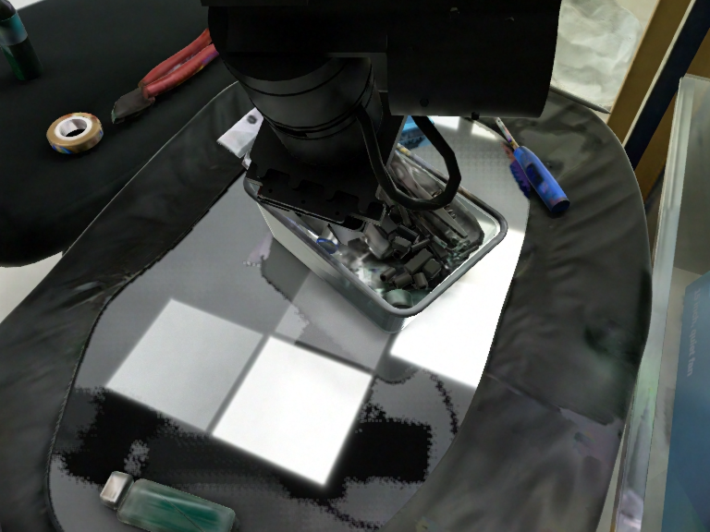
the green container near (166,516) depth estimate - 0.32 m
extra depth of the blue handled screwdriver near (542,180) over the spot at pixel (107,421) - 0.11 m
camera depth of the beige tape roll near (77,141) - 0.56 m
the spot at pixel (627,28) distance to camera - 1.22 m
